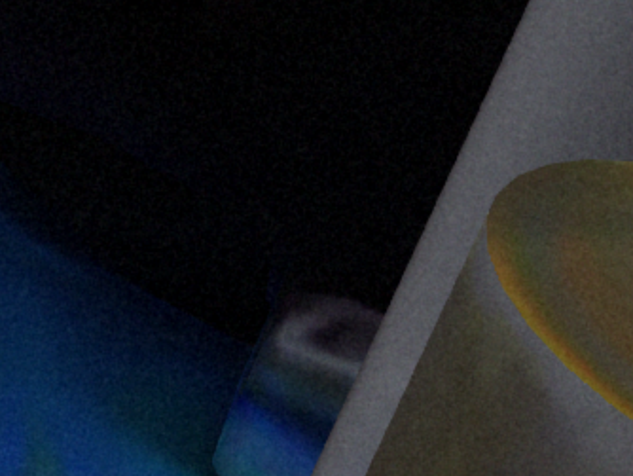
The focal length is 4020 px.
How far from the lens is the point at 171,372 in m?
0.534

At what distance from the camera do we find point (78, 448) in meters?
0.508

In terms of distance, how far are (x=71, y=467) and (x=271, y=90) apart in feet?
0.190

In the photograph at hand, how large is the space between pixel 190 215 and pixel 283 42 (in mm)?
33

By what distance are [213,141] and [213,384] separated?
32mm

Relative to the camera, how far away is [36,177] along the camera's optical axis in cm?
54.9

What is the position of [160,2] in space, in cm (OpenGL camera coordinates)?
(-2.0, 3.1, -52.6)

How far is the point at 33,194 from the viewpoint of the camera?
550 mm

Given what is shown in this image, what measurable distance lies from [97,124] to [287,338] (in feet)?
0.180

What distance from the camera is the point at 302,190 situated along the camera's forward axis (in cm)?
53.1

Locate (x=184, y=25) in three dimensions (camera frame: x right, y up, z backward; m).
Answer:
(-0.017, 0.028, -0.527)

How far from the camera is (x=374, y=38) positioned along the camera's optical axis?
0.513 m

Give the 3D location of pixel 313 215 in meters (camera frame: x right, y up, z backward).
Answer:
(0.000, 0.003, -0.533)

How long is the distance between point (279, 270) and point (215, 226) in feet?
0.034

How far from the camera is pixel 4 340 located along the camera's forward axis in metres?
0.525

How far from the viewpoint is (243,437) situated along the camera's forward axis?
50.8cm

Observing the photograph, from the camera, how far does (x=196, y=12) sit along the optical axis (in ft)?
1.724

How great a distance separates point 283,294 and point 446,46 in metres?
0.039
